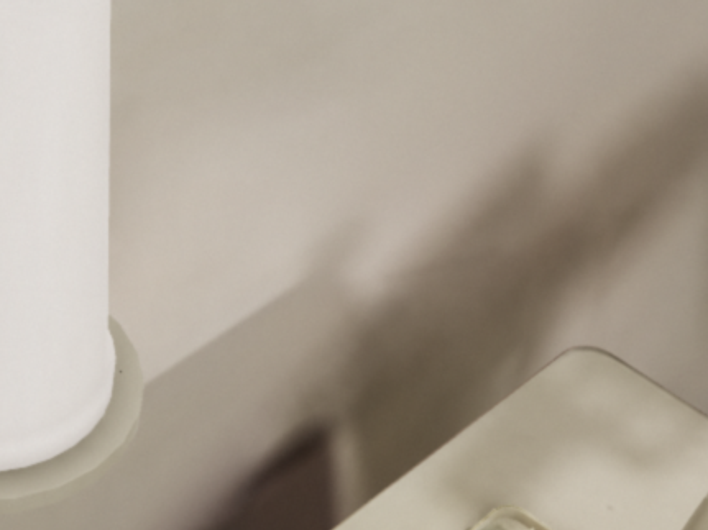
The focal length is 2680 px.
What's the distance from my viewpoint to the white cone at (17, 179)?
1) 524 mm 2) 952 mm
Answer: 1
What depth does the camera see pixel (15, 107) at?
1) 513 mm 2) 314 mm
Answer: 1
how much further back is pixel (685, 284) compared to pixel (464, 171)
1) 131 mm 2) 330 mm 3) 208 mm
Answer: 2
